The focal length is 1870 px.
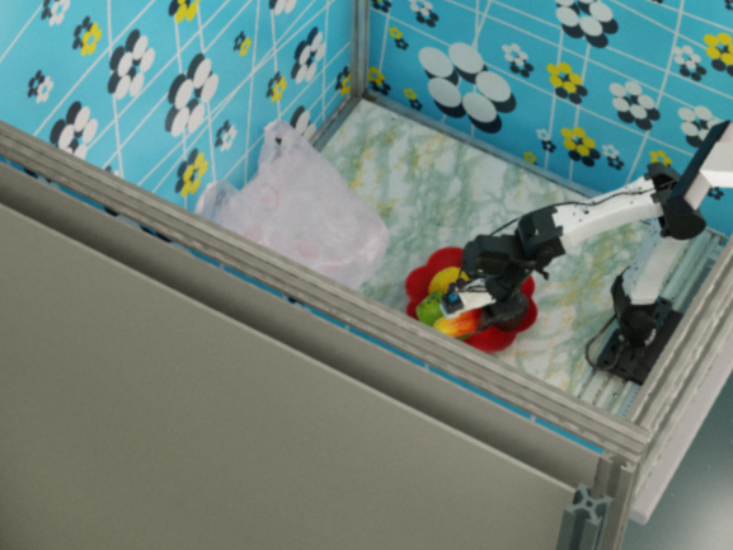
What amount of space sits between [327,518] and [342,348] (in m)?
0.312

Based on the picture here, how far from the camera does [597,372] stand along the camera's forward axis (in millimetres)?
3495

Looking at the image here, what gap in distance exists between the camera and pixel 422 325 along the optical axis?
2121mm

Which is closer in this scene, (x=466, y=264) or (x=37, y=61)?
(x=37, y=61)

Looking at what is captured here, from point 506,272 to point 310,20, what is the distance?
2.242 ft

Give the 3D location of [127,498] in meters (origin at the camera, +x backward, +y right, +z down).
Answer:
(-2.687, -0.343, 0.321)

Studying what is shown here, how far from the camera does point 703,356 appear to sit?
2.332 metres

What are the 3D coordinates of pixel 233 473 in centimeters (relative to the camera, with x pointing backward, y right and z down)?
(-244.2, -17.4, 25.8)

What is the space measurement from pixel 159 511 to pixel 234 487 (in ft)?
0.757

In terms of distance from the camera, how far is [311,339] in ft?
7.221

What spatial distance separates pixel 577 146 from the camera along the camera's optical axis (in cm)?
374.1

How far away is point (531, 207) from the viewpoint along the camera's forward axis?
372.6 cm

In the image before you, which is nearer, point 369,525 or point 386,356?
point 386,356

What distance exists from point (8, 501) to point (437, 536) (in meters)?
0.941

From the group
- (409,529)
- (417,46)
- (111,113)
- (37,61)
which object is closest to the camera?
(409,529)

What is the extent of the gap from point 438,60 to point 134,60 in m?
0.908

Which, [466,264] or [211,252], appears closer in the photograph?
[211,252]

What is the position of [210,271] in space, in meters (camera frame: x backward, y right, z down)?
(-2.210, -0.184, -0.004)

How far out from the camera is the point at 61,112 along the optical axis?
288.9 cm

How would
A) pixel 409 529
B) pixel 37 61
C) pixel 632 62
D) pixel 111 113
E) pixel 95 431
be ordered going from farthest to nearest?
pixel 632 62
pixel 111 113
pixel 37 61
pixel 95 431
pixel 409 529

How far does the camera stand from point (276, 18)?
345.1 cm

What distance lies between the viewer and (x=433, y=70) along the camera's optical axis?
380.3 centimetres

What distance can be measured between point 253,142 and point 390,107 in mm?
429
